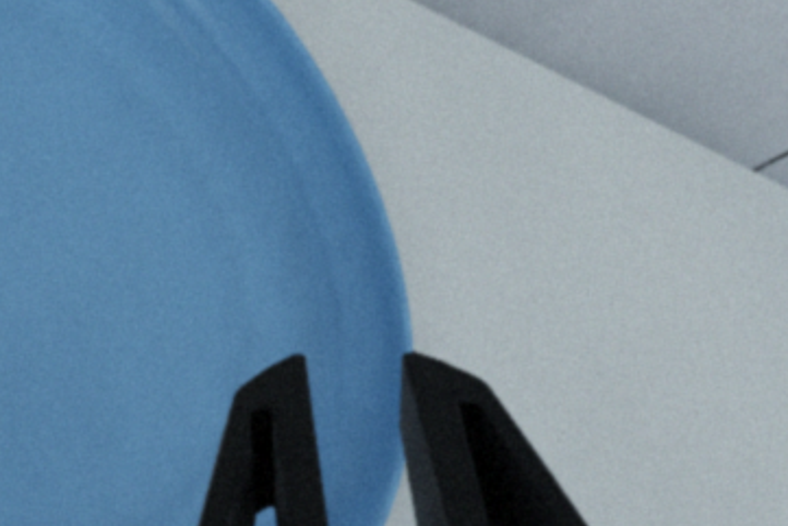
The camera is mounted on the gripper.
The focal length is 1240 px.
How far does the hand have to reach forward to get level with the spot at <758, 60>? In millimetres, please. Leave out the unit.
349
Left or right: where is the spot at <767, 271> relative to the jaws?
right
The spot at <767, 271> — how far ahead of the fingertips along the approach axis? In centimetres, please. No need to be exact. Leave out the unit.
34
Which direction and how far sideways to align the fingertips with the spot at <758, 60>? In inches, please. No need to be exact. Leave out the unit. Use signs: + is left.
-8
